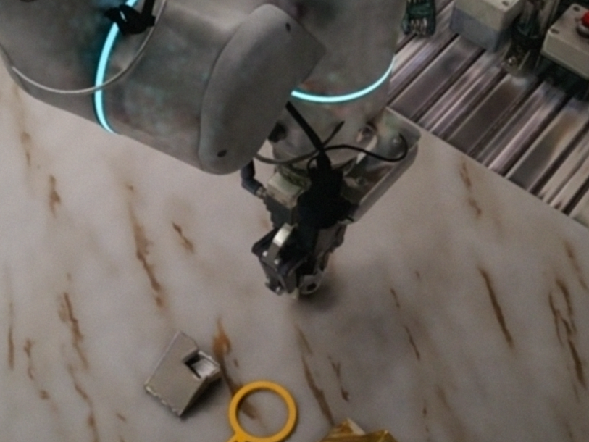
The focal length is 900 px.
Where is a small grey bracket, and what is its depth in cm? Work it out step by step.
Position in the image: (172, 366)
Edges: (160, 400), (201, 351)
Size in the image = sqrt((201 - 160)**2 + (400 - 351)**2) = 64 px
True size ~ 6.0 cm
Depth = focal length * true size / size in the image = 900 * 6.0 / 64 = 84.4 cm
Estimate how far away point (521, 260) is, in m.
0.946
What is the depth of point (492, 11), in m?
1.066
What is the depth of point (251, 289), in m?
0.914
